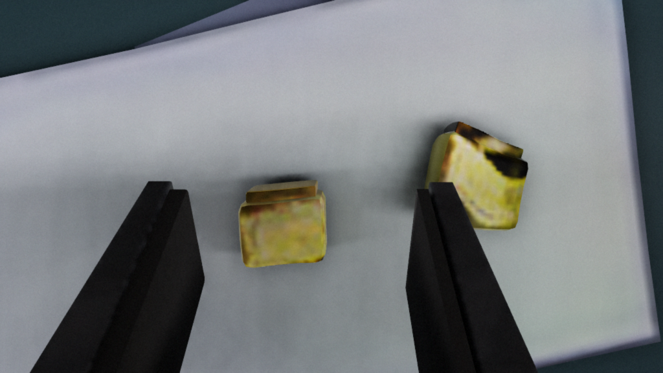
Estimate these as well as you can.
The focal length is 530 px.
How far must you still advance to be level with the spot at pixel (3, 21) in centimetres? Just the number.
9.1

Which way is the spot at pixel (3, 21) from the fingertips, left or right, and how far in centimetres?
left by 9.8

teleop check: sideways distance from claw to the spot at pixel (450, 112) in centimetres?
right by 4.2

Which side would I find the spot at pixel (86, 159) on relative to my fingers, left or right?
left

